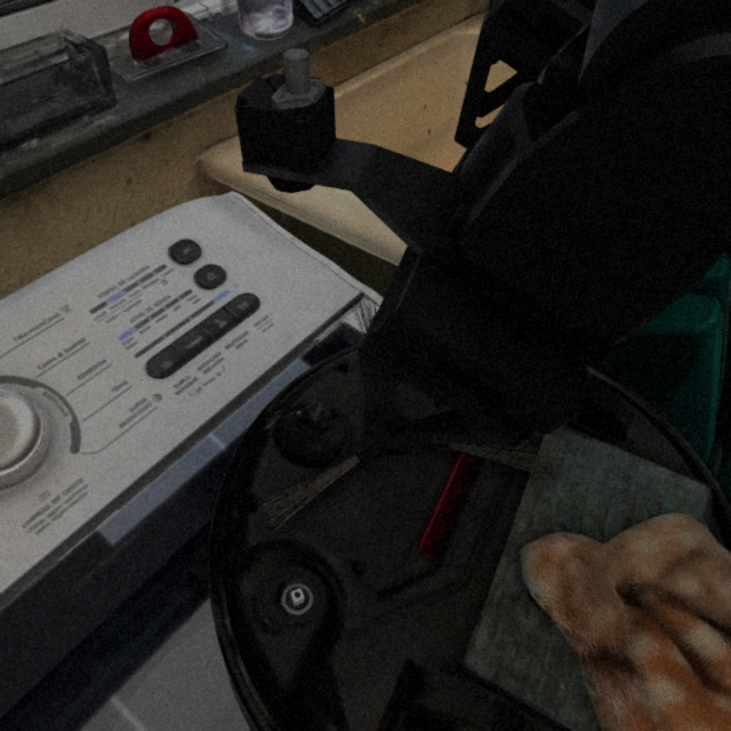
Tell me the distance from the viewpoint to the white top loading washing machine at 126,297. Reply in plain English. Close to 47.8 centimeters.
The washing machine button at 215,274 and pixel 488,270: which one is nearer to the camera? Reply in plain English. Should be pixel 488,270.
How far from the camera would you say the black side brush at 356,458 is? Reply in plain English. The depth is 34.6 centimeters.
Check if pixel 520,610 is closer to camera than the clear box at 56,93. yes
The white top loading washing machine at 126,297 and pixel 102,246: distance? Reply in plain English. About 5.1 centimeters.
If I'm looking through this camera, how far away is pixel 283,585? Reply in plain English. Estimated at 31.2 centimeters.
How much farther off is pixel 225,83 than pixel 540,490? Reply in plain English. By about 26.9 centimeters.
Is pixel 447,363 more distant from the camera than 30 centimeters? no
